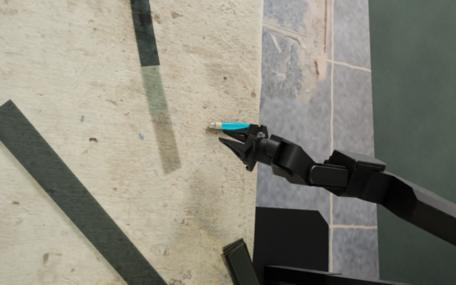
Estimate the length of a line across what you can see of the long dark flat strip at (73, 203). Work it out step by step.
Actual size ≈ 6.9 cm
Endpoints: (64, 212), (88, 191)
Size in the image = √((88 - 64)² + (212 - 191)²) = 32 px
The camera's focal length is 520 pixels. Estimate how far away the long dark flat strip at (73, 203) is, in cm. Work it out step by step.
Depth = focal length · actual size / size in the image = 520 · 6.9 / 32 = 112.1 cm
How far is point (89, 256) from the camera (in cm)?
114.4
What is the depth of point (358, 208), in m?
2.743
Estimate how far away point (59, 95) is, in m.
1.150
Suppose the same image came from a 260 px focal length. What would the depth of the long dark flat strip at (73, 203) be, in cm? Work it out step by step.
Depth = focal length · actual size / size in the image = 260 · 6.9 / 32 = 56.1 cm
